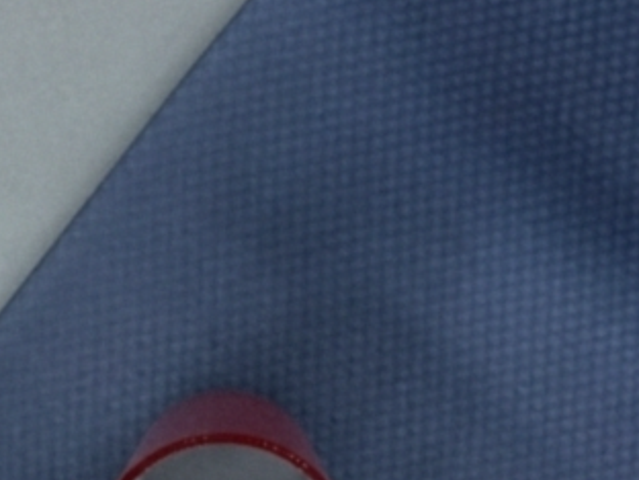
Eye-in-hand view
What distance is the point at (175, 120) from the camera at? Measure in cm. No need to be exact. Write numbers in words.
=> Thirty-two centimetres
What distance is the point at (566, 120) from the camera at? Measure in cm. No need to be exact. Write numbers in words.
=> Thirty-three centimetres
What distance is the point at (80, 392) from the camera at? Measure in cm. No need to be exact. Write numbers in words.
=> Thirty-two centimetres
